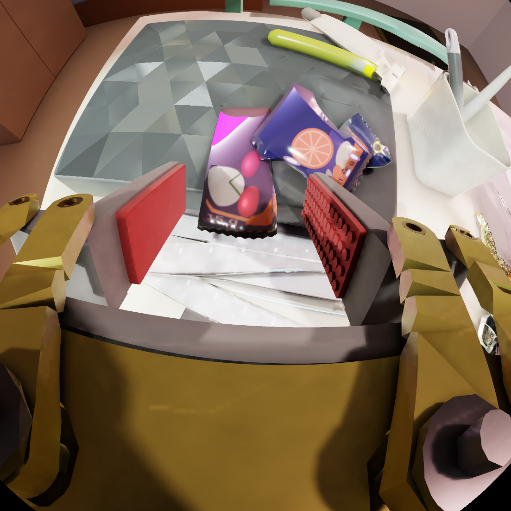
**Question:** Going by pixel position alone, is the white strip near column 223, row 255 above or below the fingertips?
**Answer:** Below.

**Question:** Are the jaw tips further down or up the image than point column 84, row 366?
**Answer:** Up.

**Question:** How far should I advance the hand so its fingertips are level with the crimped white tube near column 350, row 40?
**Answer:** 5.0 in.

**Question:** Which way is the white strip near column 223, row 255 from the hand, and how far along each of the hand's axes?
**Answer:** Left by 0.7 in; down by 2.3 in; forward by 1.4 in.

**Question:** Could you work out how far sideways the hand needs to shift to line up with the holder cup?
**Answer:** Right by 6.5 in.

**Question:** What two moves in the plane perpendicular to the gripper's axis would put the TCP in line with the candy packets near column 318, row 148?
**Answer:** Right by 1.6 in; up by 0.6 in.

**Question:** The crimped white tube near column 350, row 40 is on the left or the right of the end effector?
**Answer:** Right.

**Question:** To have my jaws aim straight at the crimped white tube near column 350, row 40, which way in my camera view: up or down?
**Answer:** Up.

